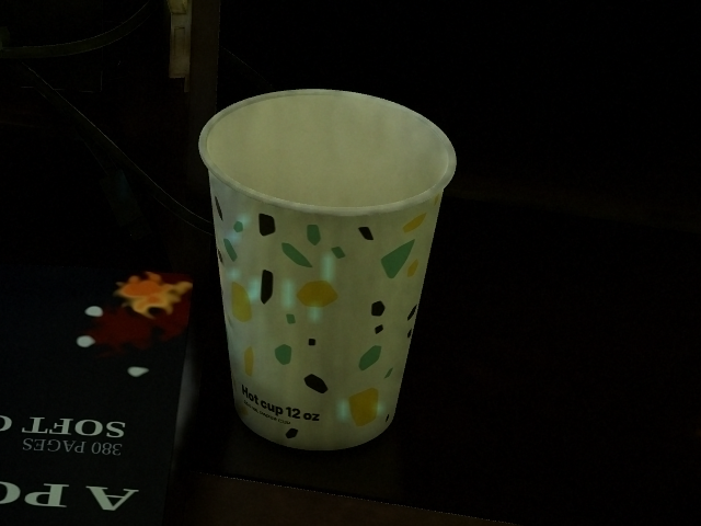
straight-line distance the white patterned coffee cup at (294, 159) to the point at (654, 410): 0.166 metres.
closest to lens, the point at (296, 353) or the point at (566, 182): The point at (296, 353).
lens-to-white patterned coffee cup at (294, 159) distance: 1.096 metres.
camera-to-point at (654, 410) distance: 1.124 metres.
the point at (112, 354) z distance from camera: 1.074 metres.
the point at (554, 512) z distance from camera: 1.064 metres.
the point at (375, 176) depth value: 1.096 metres.
